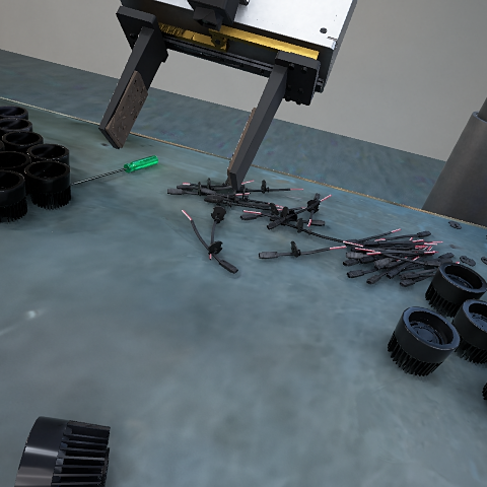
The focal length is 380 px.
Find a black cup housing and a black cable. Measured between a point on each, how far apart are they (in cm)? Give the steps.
Black cup housing: pixel (418, 337), depth ≈ 38.9 cm
Black cable: pixel (294, 254), depth ≈ 55.2 cm
Offset across the image ≈ 12.9 cm
Depth offset = 55.2 - 38.9 = 16.3 cm
Total distance = √(offset across the image² + depth offset²) = √(12.9² + 16.3²) = 20.8 cm
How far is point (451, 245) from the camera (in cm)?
65.7
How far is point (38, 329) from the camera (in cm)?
38.2
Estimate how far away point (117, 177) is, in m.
0.66
